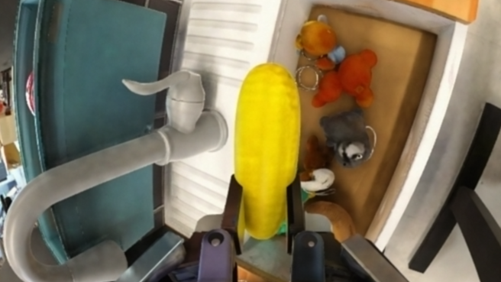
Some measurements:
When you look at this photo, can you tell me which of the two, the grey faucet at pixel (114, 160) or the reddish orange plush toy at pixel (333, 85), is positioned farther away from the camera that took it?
The reddish orange plush toy

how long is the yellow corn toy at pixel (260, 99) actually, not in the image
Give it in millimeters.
Roughly 87 mm

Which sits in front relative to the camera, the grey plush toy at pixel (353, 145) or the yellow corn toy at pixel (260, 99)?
The yellow corn toy

